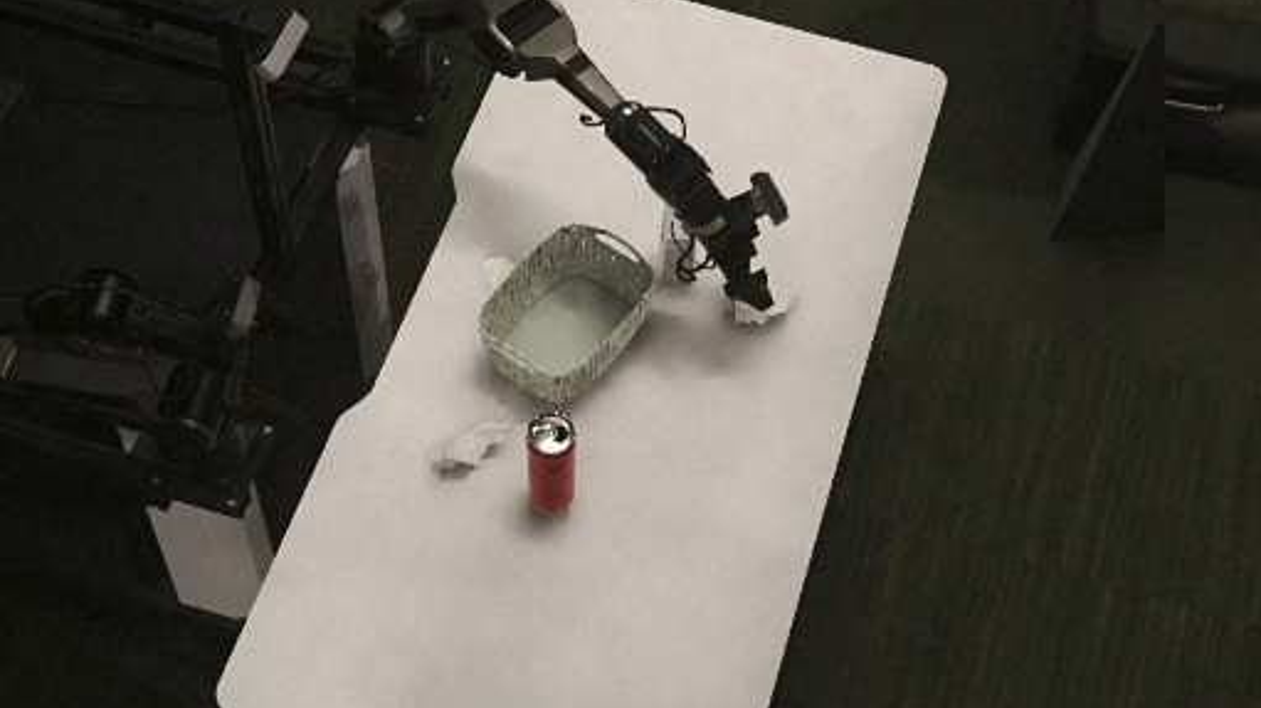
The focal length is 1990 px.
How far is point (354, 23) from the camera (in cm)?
373.4
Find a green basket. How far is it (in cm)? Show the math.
Pixel: (556, 321)
Endpoints: (519, 261), (615, 357)
Size in the image = sqrt((615 - 519)**2 + (357 - 261)**2) = 136 px
Real size ~ 16.8 cm
Distance = focal length * real size / size in the image = 1990 * 16.8 / 136 = 245.8 cm
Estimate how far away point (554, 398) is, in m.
2.441
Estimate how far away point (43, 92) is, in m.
2.656
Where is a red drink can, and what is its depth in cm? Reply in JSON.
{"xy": [541, 437], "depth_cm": 227.3}
